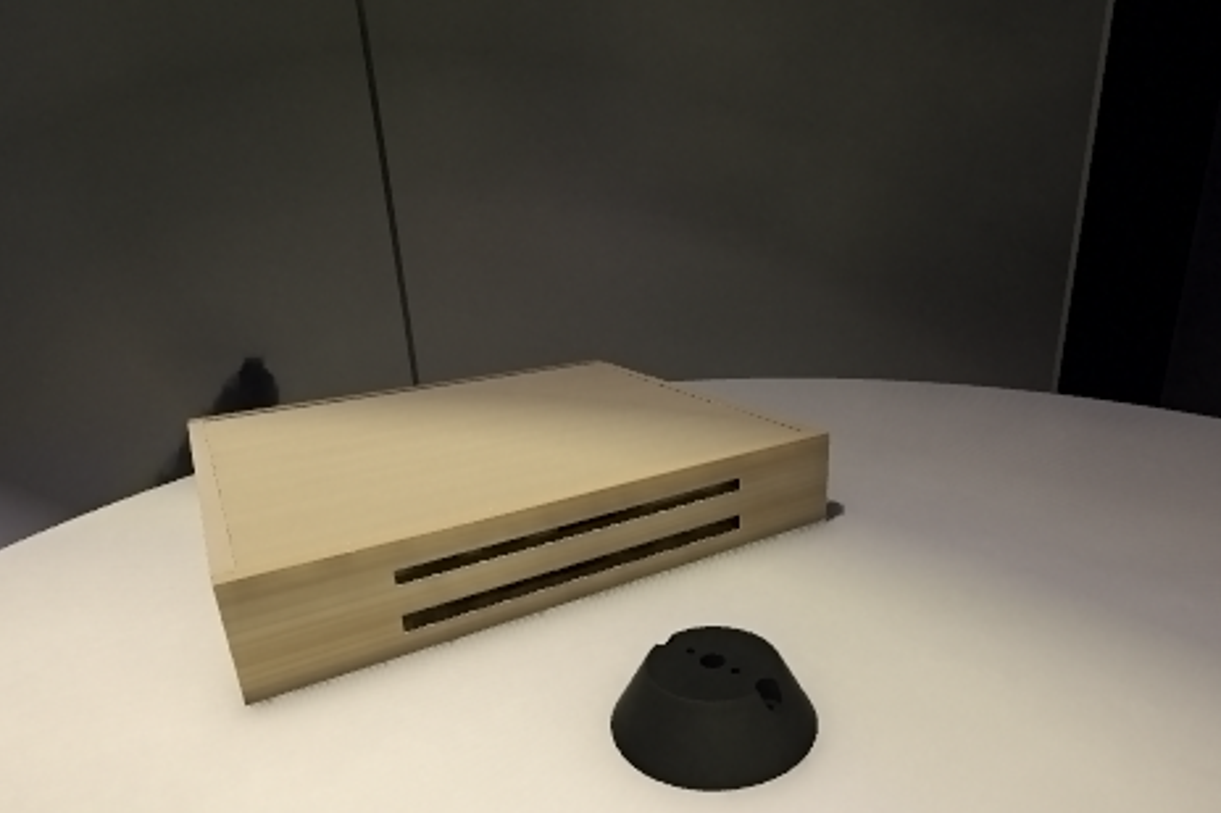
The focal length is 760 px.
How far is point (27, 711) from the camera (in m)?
0.291
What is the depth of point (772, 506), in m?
0.408
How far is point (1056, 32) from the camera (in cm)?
98.5
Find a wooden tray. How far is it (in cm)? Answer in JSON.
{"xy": [417, 453], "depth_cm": 40.9}
